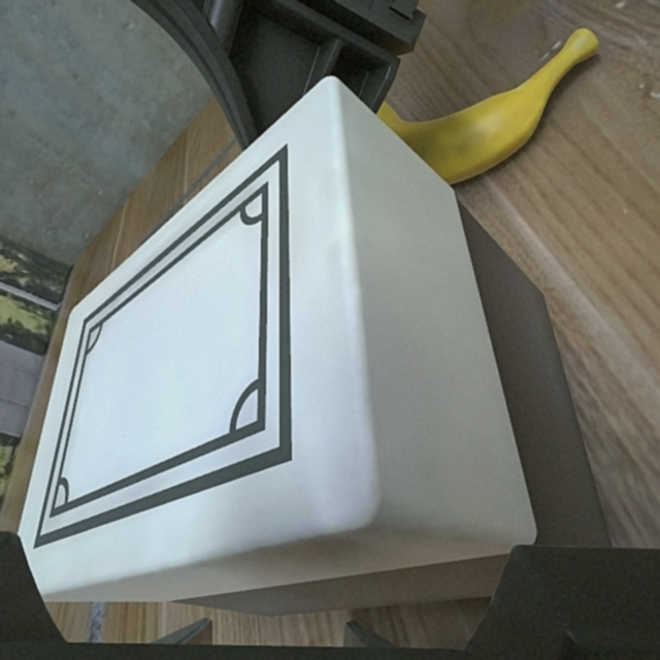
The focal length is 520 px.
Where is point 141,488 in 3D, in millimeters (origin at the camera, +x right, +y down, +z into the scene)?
(-48, 40, 132)

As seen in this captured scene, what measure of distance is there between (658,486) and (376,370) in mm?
122

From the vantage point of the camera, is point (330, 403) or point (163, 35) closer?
point (330, 403)

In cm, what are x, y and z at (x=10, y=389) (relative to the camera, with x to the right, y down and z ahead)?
(-44.3, 8.2, 71.6)

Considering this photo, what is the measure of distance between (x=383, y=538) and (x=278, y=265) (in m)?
0.064

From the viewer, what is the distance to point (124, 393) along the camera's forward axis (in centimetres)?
16.0

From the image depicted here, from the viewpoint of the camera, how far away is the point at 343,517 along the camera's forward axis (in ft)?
0.274

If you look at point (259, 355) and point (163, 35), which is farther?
point (163, 35)

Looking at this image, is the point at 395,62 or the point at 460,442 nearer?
the point at 460,442

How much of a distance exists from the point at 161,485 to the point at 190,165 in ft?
2.110

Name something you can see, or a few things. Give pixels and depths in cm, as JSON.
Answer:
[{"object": "yellow banana", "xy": [499, 134], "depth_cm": 25.4}]

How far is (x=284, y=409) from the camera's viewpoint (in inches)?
4.05

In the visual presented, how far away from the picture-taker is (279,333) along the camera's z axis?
11.3 cm

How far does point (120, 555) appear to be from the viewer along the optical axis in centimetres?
12.8

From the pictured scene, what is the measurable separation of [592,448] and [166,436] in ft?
0.467

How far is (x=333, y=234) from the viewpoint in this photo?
0.111 meters

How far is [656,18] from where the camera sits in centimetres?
24.7

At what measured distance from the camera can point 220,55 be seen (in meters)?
0.171
